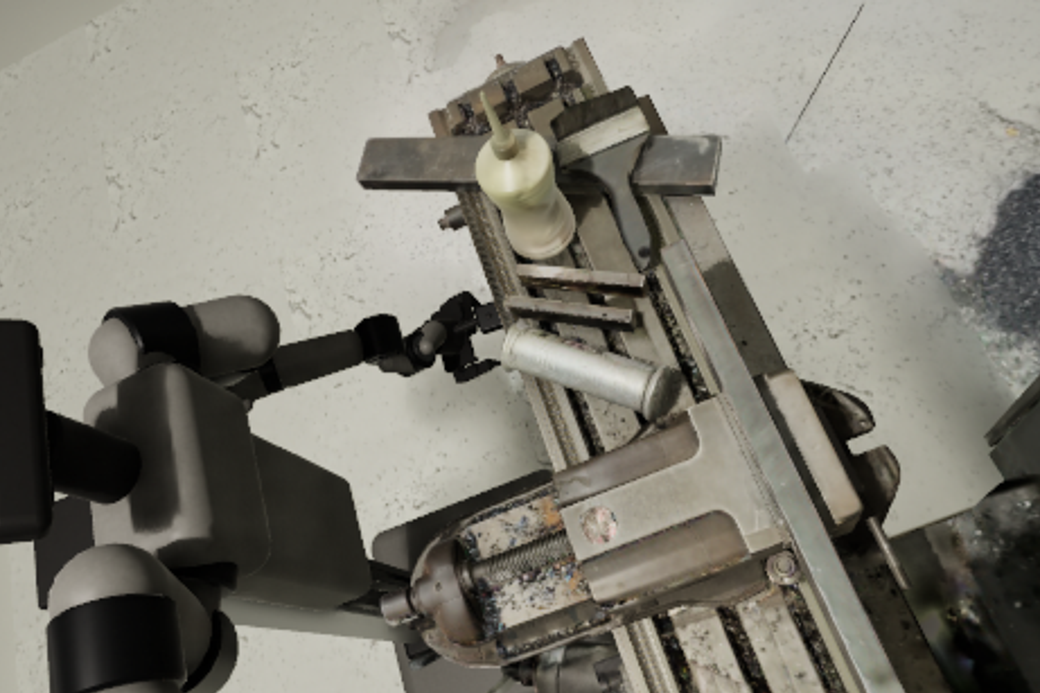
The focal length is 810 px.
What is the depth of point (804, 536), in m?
0.665
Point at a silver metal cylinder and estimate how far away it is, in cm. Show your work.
Position in the image: (542, 353)
Edges: (503, 343), (667, 396)
Size in pixels = sqrt((667 - 503)^2 + (396 - 343)^2) = 172 px
Physical size: about 18.3 cm
Depth = focal length * physical size / size in pixels = 810 * 18.3 / 172 = 86.2 cm
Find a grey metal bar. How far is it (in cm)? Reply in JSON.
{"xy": [693, 299], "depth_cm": 75.7}
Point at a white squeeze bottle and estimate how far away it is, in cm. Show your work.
Position in the image: (515, 179)
Edges: (498, 209), (554, 181)
Size in pixels = sqrt((554 - 498)^2 + (209 - 181)^2) = 63 px
Physical size: about 6.6 cm
Depth = focal length * physical size / size in pixels = 810 * 6.6 / 63 = 84.9 cm
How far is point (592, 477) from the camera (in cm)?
78.2
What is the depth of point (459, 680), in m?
1.706
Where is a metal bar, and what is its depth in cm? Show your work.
Position in the image: (567, 317)
Edges: (503, 304), (635, 321)
Size in pixels = sqrt((635 - 503)^2 + (321 - 304)^2) = 133 px
Physical size: about 15.2 cm
Depth = focal length * physical size / size in pixels = 810 * 15.2 / 133 = 92.6 cm
